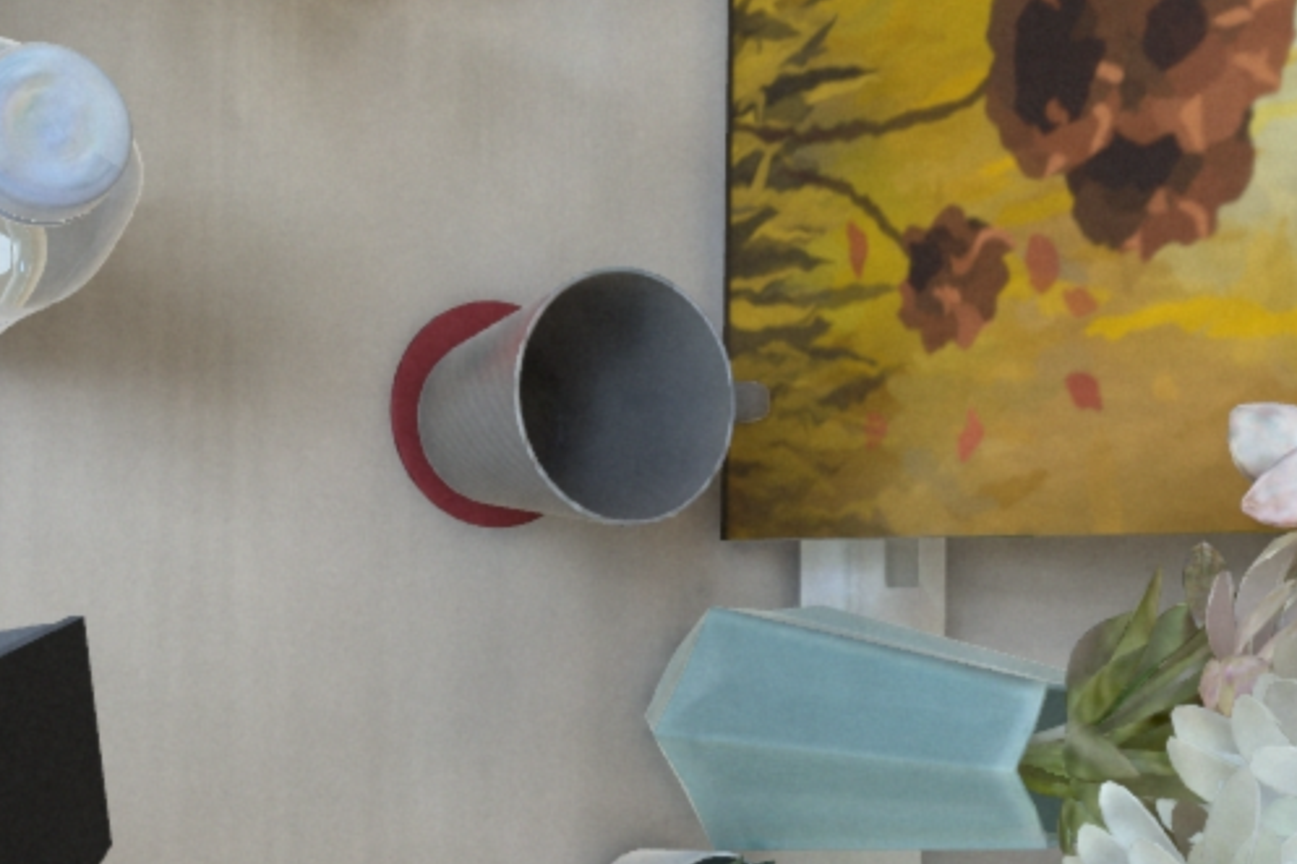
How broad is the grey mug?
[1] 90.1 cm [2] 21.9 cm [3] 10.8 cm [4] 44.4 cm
3
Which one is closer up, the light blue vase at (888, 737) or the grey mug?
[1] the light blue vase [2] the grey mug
1
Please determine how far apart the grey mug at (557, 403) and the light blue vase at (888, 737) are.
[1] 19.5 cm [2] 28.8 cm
1
